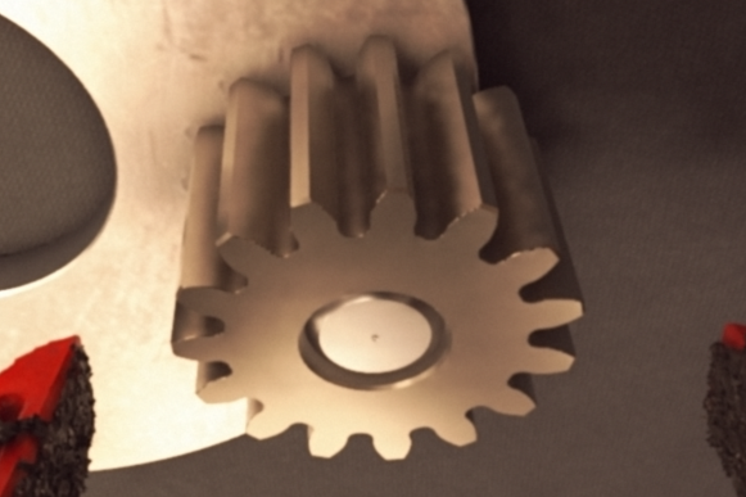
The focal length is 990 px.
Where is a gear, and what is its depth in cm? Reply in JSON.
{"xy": [330, 191], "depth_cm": 9.2}
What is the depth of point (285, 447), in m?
0.172
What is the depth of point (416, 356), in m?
0.103
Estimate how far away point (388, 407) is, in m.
0.108
